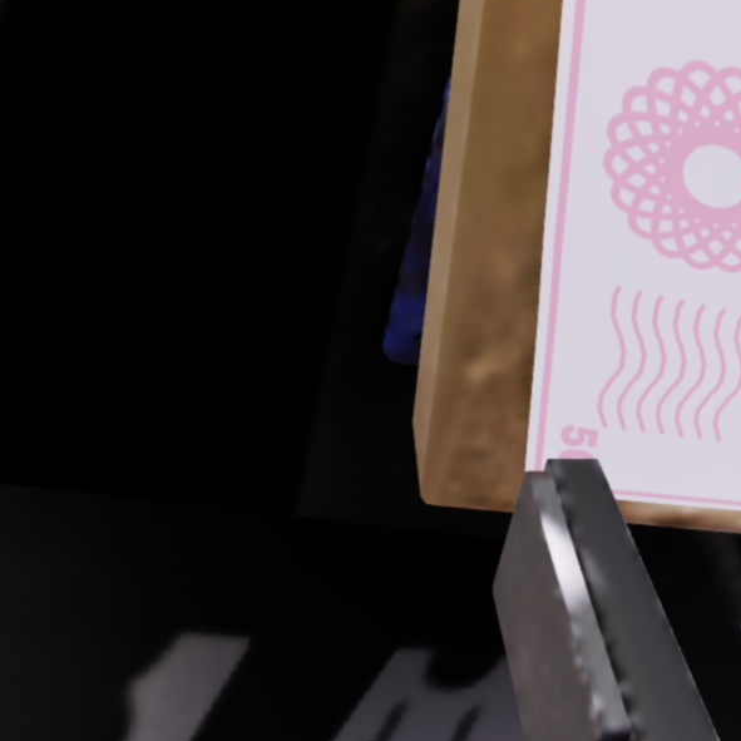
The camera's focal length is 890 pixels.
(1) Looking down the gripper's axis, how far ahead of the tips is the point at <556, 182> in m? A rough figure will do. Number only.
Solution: 0.08
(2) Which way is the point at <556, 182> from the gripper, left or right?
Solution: right
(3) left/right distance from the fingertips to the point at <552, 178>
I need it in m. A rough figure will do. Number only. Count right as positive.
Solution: 0.06
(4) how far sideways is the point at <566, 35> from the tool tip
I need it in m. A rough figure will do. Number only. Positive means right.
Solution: 0.06
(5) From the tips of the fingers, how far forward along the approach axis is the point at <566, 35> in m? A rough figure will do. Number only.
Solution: 0.08
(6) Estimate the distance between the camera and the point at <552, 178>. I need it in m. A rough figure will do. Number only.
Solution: 0.18
